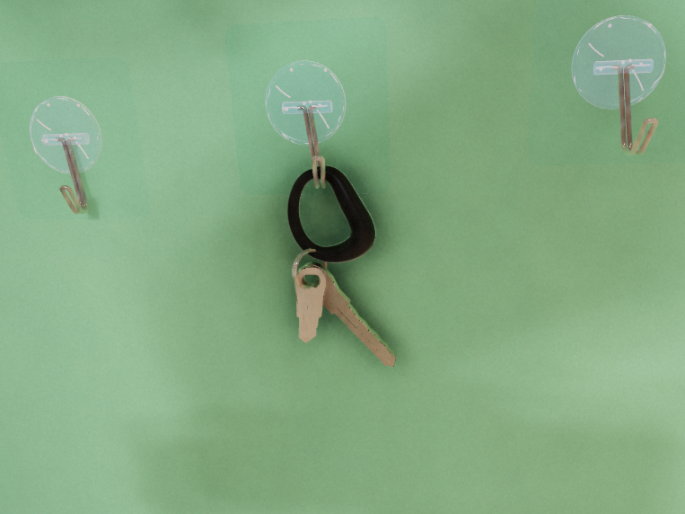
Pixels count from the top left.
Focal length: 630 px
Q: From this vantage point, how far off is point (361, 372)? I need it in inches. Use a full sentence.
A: Point (361, 372) lies at roughly 9.2 inches from the camera.
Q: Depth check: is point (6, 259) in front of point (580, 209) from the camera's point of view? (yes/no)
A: No.
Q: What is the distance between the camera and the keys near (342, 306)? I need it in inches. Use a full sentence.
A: Along the camera's viewing axis, the keys near (342, 306) are 8.6 inches out.
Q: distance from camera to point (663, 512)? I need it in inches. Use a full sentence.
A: Relative to the camera, point (663, 512) sits at a depth of 9.2 inches.
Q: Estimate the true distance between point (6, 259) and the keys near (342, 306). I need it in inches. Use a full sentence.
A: The distance separating point (6, 259) and the keys near (342, 306) is roughly 5.2 inches.
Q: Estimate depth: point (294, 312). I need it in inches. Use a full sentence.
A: Point (294, 312) has a depth from the camera of 9.1 inches.
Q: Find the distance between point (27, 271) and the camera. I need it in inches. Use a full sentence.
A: The z-distance from the camera to point (27, 271) is 9.6 inches.
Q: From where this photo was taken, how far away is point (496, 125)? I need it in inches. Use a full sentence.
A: The photo places point (496, 125) at a depth of 7.9 inches.
